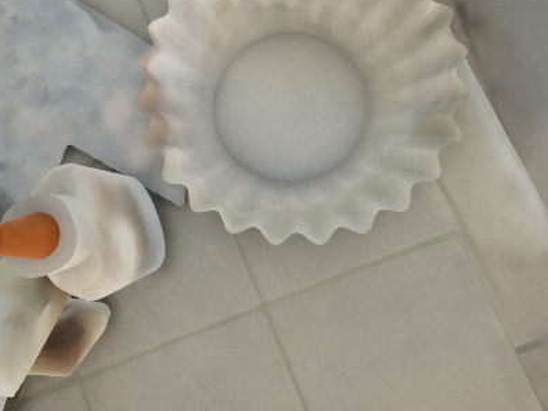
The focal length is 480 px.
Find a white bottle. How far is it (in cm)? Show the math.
Position in the image: (87, 253)
Edge pixels: (48, 172), (112, 293)
Size in the image = sqrt((112 - 48)^2 + (293 - 172)^2) = 137 px
Real size: about 5.3 cm
Depth = focal length * real size / size in the image = 480 * 5.3 / 137 = 18.6 cm
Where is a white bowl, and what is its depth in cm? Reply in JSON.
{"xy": [281, 98], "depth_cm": 27.2}
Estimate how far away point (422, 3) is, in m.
0.22
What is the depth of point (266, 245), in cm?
26.4
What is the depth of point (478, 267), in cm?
25.0
